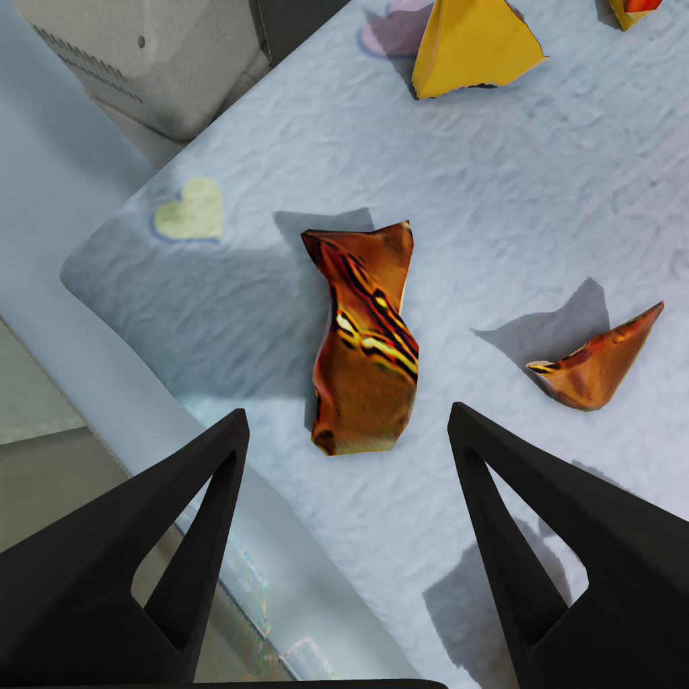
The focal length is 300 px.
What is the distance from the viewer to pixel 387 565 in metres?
0.16

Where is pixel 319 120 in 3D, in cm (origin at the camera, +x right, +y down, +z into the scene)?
(-1.5, -13.2, 17.6)

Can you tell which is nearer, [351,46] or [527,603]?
[527,603]

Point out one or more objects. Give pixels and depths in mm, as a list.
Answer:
- crumpled orange-brown paper (362, 337): 130 mm

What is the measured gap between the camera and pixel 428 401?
0.527 ft

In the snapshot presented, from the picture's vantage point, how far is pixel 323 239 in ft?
0.42

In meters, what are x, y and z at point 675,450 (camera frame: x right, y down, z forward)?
(0.177, 0.057, 0.160)

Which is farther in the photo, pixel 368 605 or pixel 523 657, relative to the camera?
pixel 368 605

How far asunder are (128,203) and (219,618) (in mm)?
747

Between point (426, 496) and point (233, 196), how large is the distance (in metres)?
0.20

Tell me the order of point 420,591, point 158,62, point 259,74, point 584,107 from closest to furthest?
1. point 420,591
2. point 584,107
3. point 158,62
4. point 259,74

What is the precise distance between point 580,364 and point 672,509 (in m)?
0.10

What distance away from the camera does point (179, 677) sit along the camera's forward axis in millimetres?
70

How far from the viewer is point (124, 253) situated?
0.17 m

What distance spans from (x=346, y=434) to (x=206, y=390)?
0.08 meters

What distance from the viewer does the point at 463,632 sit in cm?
15.3

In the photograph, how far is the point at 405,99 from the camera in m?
0.18

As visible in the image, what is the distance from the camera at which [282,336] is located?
166mm
